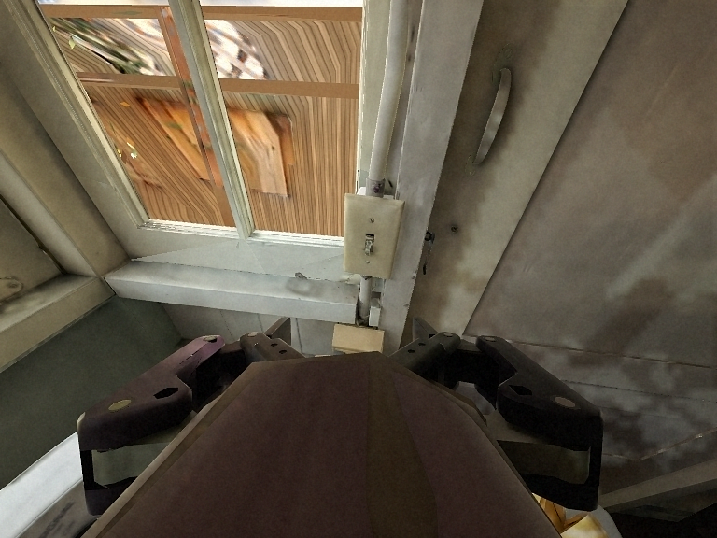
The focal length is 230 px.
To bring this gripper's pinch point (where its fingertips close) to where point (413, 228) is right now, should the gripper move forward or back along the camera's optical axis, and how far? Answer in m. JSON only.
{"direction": "forward", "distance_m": 0.101}

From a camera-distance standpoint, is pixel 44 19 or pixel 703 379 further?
pixel 703 379

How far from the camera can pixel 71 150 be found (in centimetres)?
31.4

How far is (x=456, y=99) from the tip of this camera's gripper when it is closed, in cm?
21.5

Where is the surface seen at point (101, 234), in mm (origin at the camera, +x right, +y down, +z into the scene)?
(-422, -56, 375)

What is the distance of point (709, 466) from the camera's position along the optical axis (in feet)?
2.052

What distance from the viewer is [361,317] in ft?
1.273

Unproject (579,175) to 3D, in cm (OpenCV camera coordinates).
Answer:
(26.3, -11.2, 27.2)

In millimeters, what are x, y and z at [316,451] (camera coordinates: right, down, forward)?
(-4, 18, 23)

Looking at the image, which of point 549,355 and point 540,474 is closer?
point 540,474

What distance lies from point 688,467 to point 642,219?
951 mm

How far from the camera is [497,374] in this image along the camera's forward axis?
0.347 ft

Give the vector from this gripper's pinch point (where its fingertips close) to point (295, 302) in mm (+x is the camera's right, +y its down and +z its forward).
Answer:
(-96, 10, 189)

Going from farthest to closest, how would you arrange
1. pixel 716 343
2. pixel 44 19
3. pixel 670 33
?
pixel 716 343 → pixel 44 19 → pixel 670 33

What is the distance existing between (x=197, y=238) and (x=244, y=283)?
105 mm

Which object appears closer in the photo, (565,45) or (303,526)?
(303,526)

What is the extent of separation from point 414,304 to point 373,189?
25.8 centimetres

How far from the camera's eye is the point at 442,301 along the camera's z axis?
0.415 metres

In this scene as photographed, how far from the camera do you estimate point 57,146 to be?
1.026ft

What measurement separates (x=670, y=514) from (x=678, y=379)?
996 millimetres

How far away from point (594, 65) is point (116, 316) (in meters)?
0.737

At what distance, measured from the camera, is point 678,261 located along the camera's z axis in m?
0.317

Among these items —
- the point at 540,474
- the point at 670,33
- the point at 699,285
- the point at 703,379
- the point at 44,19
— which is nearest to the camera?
the point at 540,474

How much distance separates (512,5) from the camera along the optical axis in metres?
0.206

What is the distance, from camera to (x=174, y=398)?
0.067 metres

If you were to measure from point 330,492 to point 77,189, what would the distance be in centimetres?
54.2

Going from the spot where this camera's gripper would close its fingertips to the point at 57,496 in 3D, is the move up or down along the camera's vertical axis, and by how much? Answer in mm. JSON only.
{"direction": "down", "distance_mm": 146}
